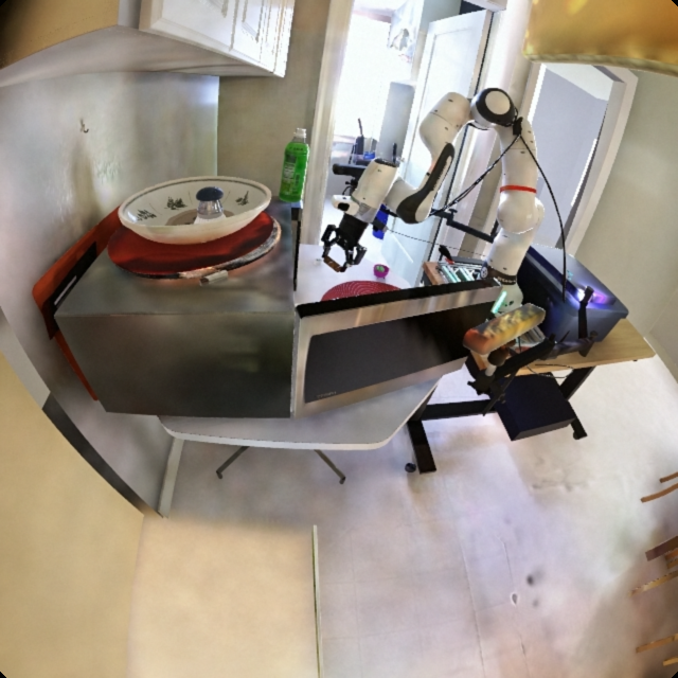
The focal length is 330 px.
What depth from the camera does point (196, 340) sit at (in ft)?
1.59

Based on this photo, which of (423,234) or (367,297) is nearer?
(367,297)

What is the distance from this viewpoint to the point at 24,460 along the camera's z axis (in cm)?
43.9

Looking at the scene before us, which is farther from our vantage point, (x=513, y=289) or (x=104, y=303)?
(x=513, y=289)

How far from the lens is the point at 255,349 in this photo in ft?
1.69

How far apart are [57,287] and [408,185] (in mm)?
875

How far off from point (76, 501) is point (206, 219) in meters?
0.81

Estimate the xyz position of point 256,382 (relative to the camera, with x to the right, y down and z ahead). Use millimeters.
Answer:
(-148, 79, 573)

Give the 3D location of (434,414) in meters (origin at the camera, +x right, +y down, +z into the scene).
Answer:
(0.464, 0.366, 1.510)

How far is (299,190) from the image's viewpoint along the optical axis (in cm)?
80.5

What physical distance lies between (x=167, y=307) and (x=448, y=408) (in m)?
1.42

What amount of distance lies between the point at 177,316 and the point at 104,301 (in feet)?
0.49

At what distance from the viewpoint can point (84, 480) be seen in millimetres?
665

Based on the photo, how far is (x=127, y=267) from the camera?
19.75 inches

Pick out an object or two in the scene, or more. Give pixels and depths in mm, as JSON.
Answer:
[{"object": "large bowl", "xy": [154, 208], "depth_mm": 640}, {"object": "green drink bottle", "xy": [291, 183], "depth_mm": 784}, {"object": "microwave", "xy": [181, 356], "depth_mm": 504}, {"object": "cabinet door", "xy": [285, 18], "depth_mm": 821}]

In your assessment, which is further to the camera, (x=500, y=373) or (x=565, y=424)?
(x=565, y=424)

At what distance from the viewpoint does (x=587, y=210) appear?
1.67 metres

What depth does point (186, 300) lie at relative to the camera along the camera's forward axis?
471 mm
